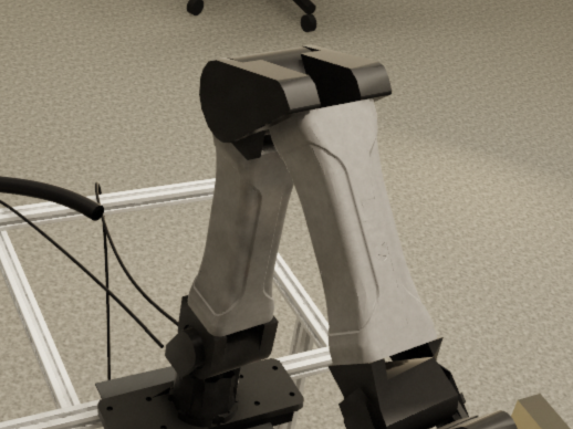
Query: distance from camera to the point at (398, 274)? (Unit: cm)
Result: Around 74 cm.
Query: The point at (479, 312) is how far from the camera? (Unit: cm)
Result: Around 235 cm.
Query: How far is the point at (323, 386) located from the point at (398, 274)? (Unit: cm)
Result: Around 139 cm.
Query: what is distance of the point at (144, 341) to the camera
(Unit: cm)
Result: Around 212 cm.
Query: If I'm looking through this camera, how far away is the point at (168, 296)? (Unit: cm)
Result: Around 224 cm.
